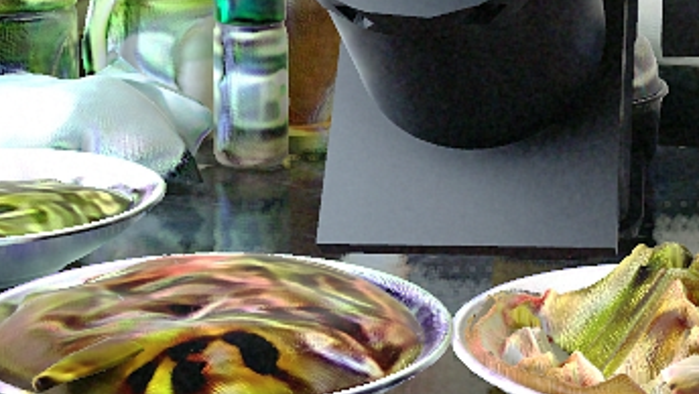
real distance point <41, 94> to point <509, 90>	60 cm.
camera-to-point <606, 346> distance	61 cm.
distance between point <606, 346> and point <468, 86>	29 cm.
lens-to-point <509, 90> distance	34 cm.
